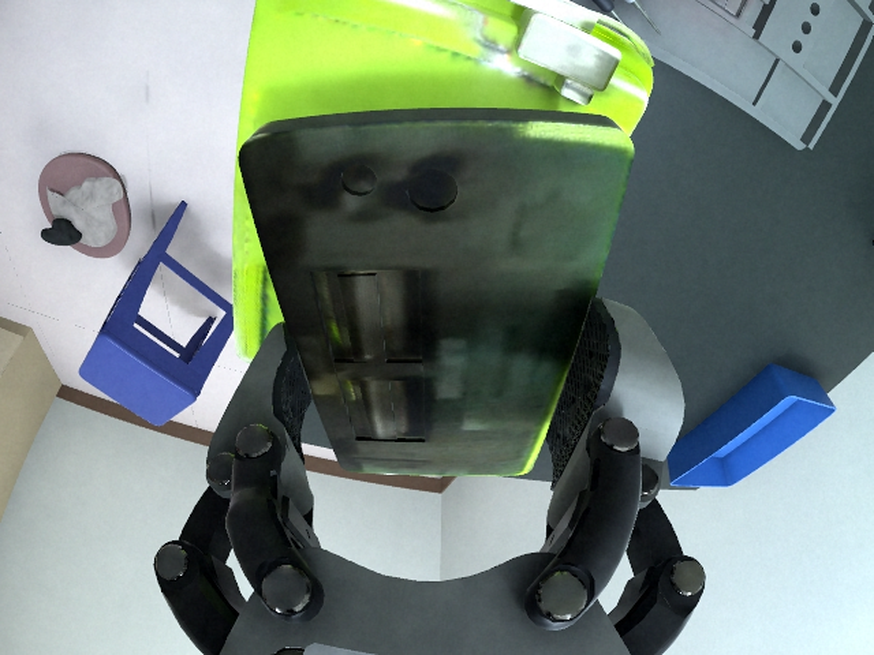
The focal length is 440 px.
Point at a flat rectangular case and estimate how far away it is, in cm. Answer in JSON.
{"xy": [471, 261], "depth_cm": 9.5}
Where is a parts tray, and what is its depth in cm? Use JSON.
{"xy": [790, 393], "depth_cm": 31.5}
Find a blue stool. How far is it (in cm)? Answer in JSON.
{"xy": [144, 380], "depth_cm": 82.0}
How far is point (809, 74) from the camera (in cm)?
15.0
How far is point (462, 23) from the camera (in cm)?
9.0
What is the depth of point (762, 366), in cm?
35.3
